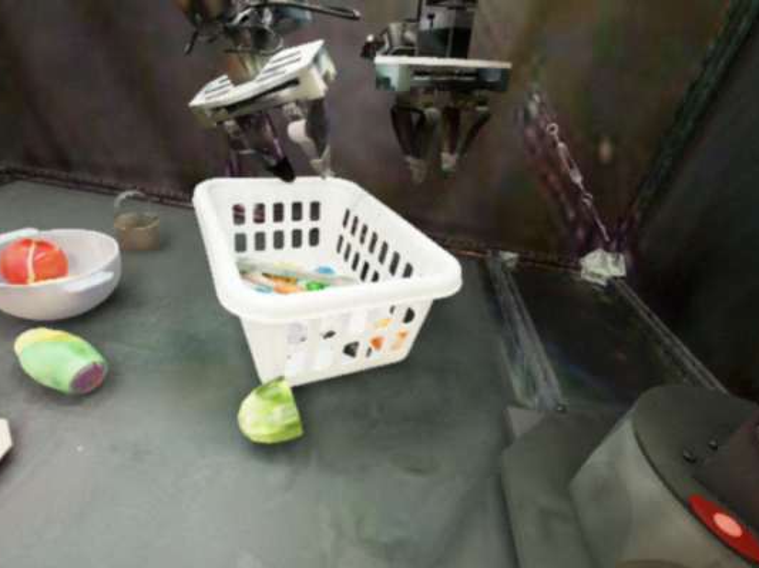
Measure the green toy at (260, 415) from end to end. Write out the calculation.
Actual size: about 4.2 cm
Opposite edges: (239, 422), (295, 404)
Apparent size = sqrt((295 - 239)^2 + (422 - 404)^2) = 59 px
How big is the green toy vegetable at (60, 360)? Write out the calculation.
Actual size: about 7.9 cm
Opposite edges: (14, 345), (105, 375)
Apparent size = sqrt((105 - 14)^2 + (375 - 345)^2) = 96 px
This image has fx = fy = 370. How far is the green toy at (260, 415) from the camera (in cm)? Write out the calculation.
Depth = focal length * actual size / apparent size = 370 * 4.2 / 59 = 26.3 cm
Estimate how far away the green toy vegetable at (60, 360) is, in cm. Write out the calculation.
Depth = focal length * actual size / apparent size = 370 * 7.9 / 96 = 30.4 cm
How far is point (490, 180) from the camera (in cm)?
55.6
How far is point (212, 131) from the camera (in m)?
0.591
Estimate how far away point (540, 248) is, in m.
0.598
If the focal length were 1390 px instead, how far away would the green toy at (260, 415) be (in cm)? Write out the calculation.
Depth = focal length * actual size / apparent size = 1390 * 4.2 / 59 = 98.9 cm
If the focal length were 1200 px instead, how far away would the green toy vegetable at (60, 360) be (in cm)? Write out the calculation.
Depth = focal length * actual size / apparent size = 1200 * 7.9 / 96 = 98.8 cm
